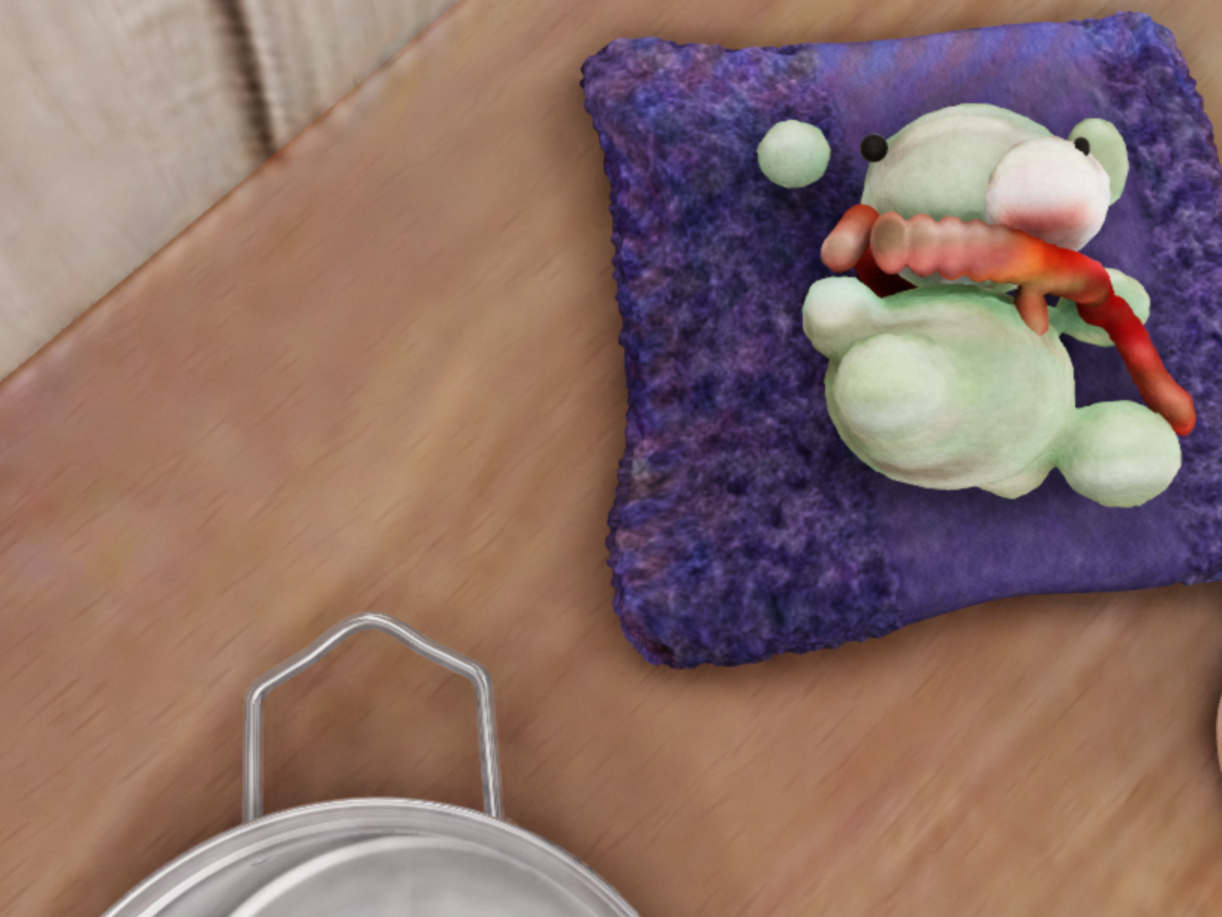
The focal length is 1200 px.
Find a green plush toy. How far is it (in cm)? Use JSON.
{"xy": [963, 237], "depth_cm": 16.2}
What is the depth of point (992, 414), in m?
0.16
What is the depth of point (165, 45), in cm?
18.0
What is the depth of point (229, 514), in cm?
20.2
